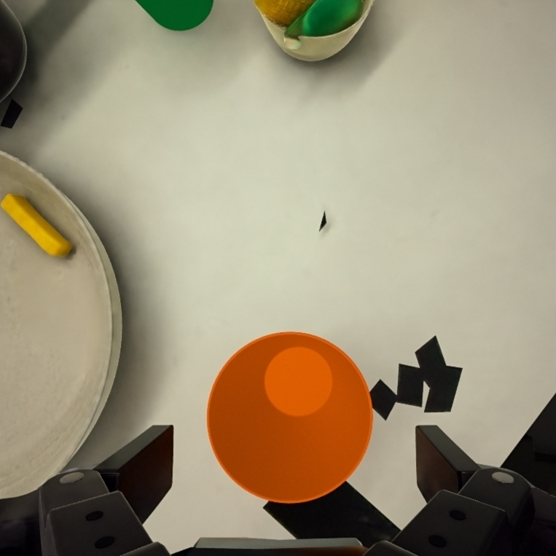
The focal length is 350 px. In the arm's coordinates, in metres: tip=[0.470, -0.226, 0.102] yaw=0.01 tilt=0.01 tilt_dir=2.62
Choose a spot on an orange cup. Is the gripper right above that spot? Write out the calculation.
Orange cup: at (273, 447)
Where the gripper would land: (304, 382)
Offset right in the image ≈ -0.016 m
Offset up in the image ≈ -0.029 m
Image right, in the arm's axes = (cos(yaw), sin(yaw)) = (cos(0.01), sin(0.01)) = (1.000, 0.010)
Image up, in the arm's axes = (-sin(yaw), cos(yaw)) = (-0.010, 1.000)
Move = offset right × image right + offset up × image up = -0.016 × (1.000, 0.010) + (-0.029) × (-0.010, 1.000) = (-0.016, -0.029) m
Target = tip + move = (0.470, -0.226) + (-0.016, -0.029) = (0.454, -0.255) m
Distance to move = √((-0.016)² + (-0.029)²) = 0.033 m
Lined up (within 0.02 m)? 0.033 ≥ 0.02, so no
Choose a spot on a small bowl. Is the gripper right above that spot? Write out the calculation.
Small bowl: at (329, 44)
Where the gripper would land: (304, 382)
Offset right in the image ≈ 0.017 m
Offset up in the image ≈ 0.225 m
Image right, in the arm's axes = (cos(yaw), sin(yaw)) = (cos(0.01), sin(0.01)) = (1.000, 0.010)
Image up, in the arm's axes = (-sin(yaw), cos(yaw)) = (-0.010, 1.000)
Move = offset right × image right + offset up × image up = 0.017 × (1.000, 0.010) + 0.225 × (-0.010, 1.000) = (0.015, 0.225) m
Target = tip + move = (0.470, -0.226) + (0.015, 0.225) = (0.485, -0.001) m
Distance to move = √(0.015² + 0.225²) = 0.225 m
Lined up (within 0.02 m)? 0.225 ≥ 0.02, so no
